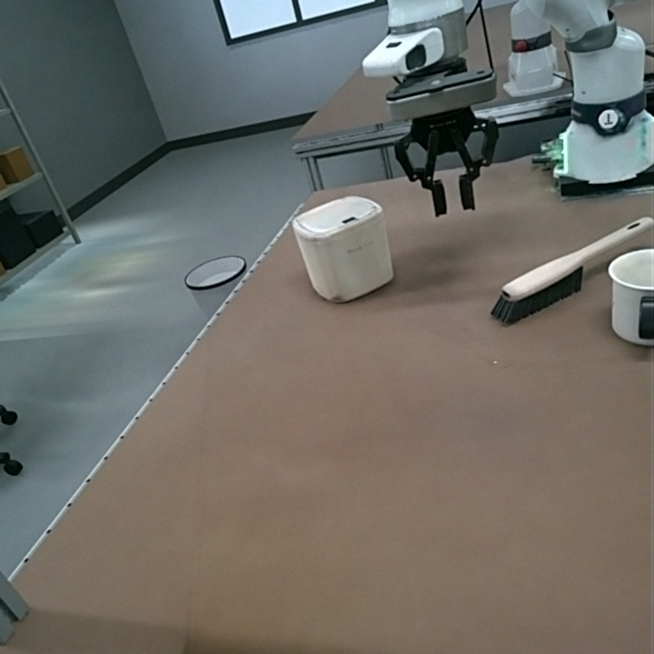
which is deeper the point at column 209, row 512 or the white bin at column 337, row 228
the white bin at column 337, row 228
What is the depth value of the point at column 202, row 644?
52.7cm
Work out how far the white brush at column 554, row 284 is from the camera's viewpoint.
82.8cm
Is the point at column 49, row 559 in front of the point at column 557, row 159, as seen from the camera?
yes
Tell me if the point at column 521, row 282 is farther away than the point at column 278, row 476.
yes
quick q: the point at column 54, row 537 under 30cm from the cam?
no
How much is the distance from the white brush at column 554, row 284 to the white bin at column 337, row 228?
32.5cm
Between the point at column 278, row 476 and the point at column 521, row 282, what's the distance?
42.2cm
